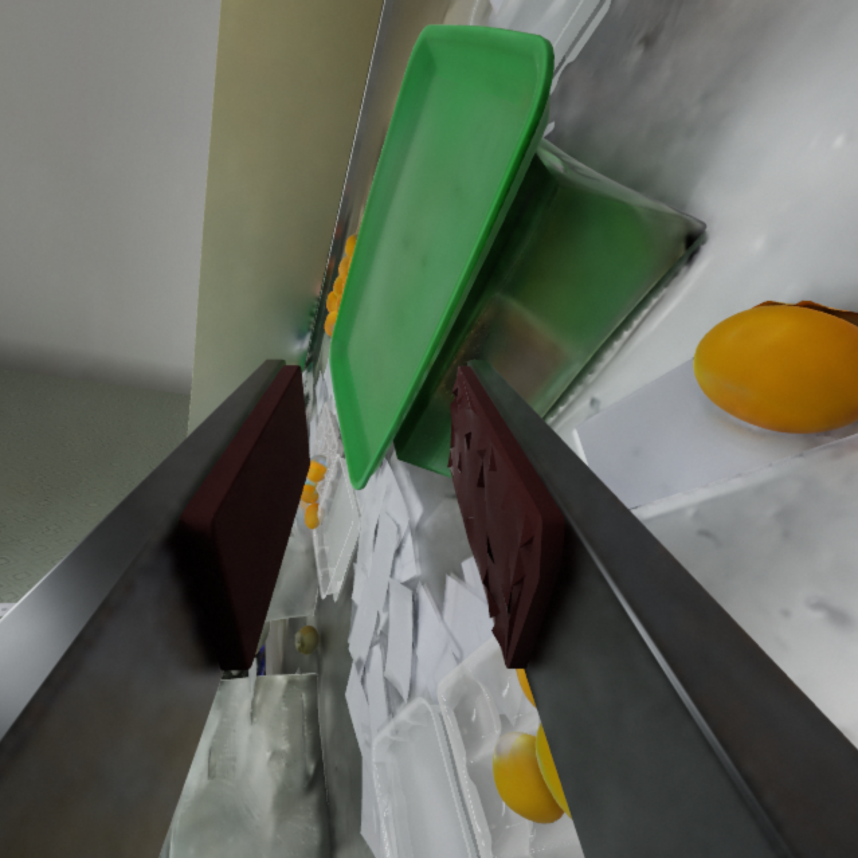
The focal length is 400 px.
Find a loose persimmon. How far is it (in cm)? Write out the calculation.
Pixel: (800, 386)
Edge pixels: (792, 303), (792, 433)
Apparent span = 433 - 303 = 130 px
Real span ≈ 4.8 cm
Distance from the camera = focal length · real span / apparent span = 400 · 4.8 / 130 = 14.8 cm
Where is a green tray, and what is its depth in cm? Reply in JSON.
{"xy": [404, 298], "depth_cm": 31.1}
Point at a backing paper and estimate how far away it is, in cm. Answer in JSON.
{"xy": [361, 642], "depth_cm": 54.9}
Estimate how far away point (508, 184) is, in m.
0.176
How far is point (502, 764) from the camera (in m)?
0.240
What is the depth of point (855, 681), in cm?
14.4
